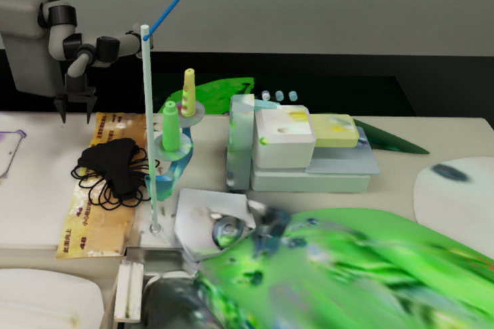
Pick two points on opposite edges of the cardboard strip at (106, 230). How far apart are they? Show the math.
True size ≈ 18.3 cm
Endpoints: (66, 219), (129, 237)
Size in the image = √((129 − 66)² + (237 − 219)²) = 66 px
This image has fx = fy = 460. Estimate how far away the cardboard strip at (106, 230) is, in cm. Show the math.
Distance = focal length × true size / size in the image = 460 × 18.3 / 66 = 127.5 cm
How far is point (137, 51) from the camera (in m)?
1.392
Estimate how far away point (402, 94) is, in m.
2.146
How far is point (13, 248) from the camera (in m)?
1.183
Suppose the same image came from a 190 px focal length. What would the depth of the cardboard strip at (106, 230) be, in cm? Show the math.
Distance = focal length × true size / size in the image = 190 × 18.3 / 66 = 52.7 cm
